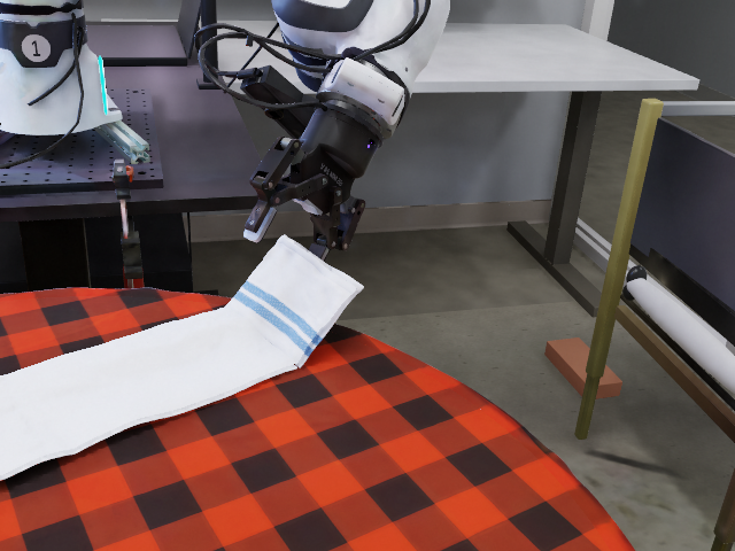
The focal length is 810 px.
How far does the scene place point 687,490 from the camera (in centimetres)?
177.4

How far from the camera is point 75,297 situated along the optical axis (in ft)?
2.917

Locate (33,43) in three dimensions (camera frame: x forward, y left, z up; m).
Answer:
(1.006, 0.414, 0.288)

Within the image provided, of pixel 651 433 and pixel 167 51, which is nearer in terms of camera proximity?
pixel 167 51

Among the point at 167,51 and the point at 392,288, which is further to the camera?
the point at 392,288

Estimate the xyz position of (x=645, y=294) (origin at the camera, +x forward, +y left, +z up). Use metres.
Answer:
(1.600, -0.549, -0.037)

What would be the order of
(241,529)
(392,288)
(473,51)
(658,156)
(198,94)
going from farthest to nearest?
1. (392,288)
2. (473,51)
3. (658,156)
4. (198,94)
5. (241,529)

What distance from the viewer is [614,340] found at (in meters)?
2.330

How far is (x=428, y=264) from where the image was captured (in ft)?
8.871

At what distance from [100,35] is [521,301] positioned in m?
1.427

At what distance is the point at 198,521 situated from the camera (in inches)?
23.82

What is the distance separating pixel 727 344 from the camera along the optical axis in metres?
2.153

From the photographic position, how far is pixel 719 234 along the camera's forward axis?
4.588 ft

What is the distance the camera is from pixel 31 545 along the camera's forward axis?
1.887 ft

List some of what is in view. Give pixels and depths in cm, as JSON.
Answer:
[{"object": "white towel", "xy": [300, 293], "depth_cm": 83.6}]

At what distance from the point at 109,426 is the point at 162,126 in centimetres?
70.2

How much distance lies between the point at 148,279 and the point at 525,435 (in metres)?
1.108

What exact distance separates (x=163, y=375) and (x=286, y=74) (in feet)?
4.156
